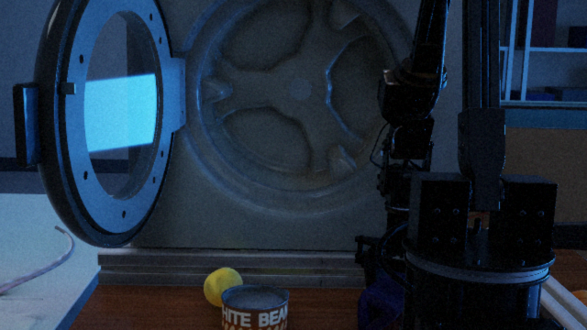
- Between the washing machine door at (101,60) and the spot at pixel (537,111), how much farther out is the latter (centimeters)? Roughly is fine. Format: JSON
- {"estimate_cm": 48}
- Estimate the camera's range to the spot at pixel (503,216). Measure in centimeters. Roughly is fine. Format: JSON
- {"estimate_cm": 46}
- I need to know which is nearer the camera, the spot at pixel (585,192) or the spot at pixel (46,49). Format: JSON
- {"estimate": "spot at pixel (46,49)"}
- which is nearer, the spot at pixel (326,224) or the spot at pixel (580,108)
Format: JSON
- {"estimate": "spot at pixel (326,224)"}
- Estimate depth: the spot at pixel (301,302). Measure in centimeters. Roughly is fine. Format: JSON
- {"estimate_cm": 76}
